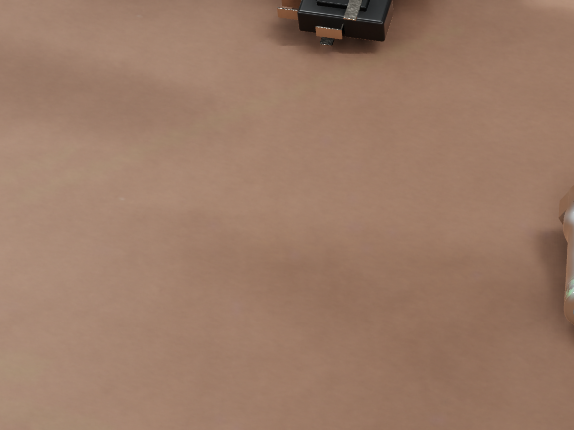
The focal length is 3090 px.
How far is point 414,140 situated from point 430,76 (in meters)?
0.039

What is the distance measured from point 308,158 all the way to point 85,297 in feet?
0.344

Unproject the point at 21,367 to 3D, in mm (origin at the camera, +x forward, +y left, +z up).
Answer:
(1016, 87, -50)

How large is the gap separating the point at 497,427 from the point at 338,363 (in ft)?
0.197

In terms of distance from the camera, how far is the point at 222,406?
998 mm

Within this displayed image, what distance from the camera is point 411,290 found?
1.040 meters

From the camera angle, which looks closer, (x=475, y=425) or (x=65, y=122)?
(x=475, y=425)

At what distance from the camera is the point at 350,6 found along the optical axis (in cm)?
113.8

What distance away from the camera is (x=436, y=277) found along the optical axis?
104.5 centimetres

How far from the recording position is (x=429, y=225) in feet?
3.499

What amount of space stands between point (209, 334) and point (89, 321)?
4.1 centimetres

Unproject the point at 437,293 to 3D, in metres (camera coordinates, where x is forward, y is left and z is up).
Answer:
(1.039, -0.051, -0.026)

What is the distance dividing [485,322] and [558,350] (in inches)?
1.09

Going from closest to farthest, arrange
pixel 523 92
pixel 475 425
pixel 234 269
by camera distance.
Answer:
pixel 475 425 → pixel 234 269 → pixel 523 92

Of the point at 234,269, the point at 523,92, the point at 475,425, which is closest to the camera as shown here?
the point at 475,425

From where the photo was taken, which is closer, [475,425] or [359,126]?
[475,425]

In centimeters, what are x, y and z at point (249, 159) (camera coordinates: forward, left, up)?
(109.8, 1.3, 2.0)

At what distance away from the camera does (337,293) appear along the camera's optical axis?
1.040m

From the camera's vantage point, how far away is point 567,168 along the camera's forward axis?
1.089 meters

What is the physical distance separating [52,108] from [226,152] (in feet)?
0.229

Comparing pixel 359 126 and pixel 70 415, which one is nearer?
pixel 70 415

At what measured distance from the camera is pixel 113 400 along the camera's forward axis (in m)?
1.002

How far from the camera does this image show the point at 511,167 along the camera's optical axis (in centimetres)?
109.0
